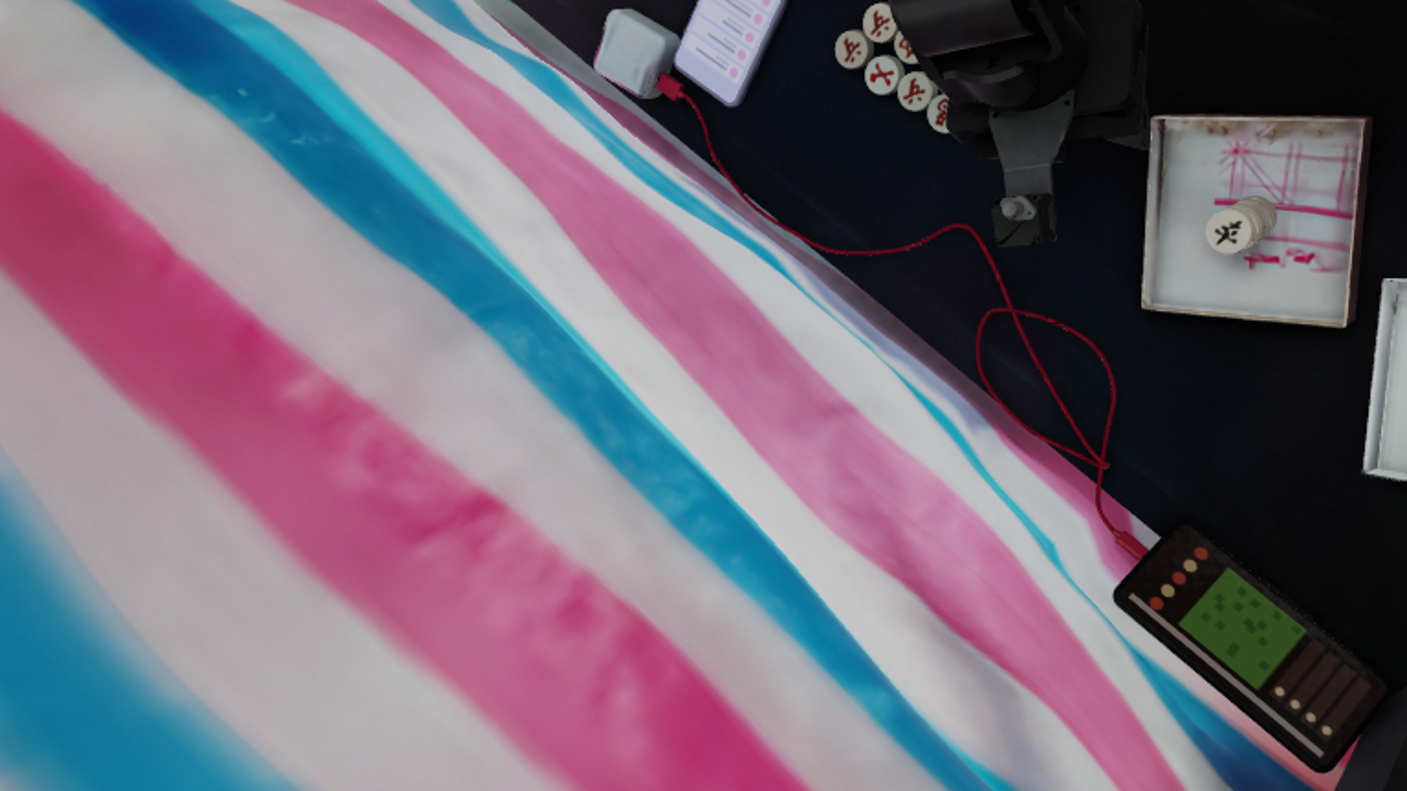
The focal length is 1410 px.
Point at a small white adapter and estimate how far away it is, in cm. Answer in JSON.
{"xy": [632, 68], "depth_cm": 108.6}
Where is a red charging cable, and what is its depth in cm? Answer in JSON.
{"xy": [1103, 451], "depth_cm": 94.8}
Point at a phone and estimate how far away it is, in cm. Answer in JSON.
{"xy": [728, 66], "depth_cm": 105.1}
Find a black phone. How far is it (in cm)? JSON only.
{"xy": [1226, 649], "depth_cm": 89.2}
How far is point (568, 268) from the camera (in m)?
0.825
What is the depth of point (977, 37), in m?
0.682
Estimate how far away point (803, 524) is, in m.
0.786
